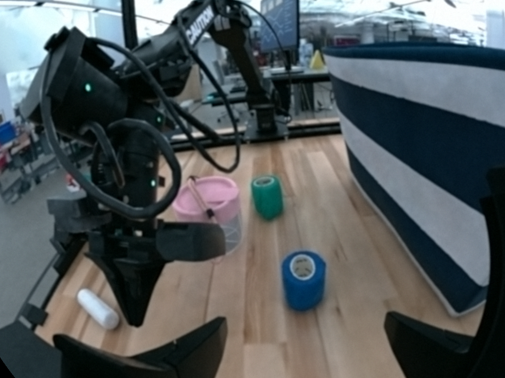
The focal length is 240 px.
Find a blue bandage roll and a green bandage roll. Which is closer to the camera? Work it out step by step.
Blue bandage roll: at (309, 278), depth ≈ 20.6 cm
Green bandage roll: at (266, 193), depth ≈ 35.8 cm
Comparison: 20.6 < 35.8
Answer: blue bandage roll
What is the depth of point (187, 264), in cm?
29.3
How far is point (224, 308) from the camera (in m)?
0.231
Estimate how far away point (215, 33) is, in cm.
39.0
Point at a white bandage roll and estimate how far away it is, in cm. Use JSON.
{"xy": [99, 310], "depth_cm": 18.1}
